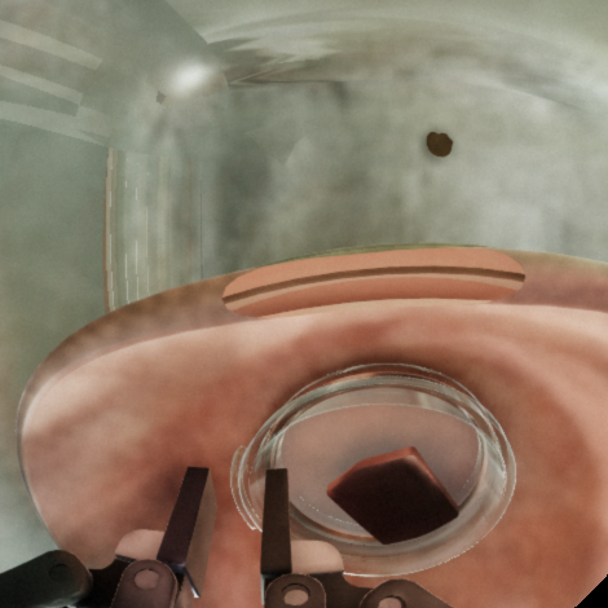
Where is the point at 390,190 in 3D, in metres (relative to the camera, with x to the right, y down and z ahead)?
(0.029, -0.036, 0.094)

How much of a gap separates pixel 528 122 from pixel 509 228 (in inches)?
1.58

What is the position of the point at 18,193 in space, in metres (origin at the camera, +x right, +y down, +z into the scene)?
(-0.077, -0.028, 0.054)

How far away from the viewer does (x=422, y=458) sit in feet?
0.27

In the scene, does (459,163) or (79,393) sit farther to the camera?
(459,163)

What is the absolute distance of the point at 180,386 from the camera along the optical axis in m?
0.07

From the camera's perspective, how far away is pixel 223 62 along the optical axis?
0.08 metres

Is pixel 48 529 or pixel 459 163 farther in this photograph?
pixel 459 163

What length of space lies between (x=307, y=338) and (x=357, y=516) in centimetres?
7.1

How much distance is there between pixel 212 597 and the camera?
0.245ft

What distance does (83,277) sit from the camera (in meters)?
0.08

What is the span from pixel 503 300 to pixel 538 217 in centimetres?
10.5

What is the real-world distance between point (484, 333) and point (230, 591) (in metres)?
0.12

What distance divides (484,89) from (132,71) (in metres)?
0.12

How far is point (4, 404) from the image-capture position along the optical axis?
0.178 ft

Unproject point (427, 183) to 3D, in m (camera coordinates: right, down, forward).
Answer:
(0.041, -0.038, 0.091)

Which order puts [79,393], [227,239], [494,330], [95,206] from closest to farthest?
[79,393]
[494,330]
[95,206]
[227,239]

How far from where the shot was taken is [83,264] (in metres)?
0.08

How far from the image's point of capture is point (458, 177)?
0.288 ft

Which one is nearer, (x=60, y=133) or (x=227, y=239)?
(x=60, y=133)

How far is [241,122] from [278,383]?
9.2cm

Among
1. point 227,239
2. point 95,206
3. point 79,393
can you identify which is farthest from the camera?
point 227,239

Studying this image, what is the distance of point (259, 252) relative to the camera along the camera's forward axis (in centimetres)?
10.8
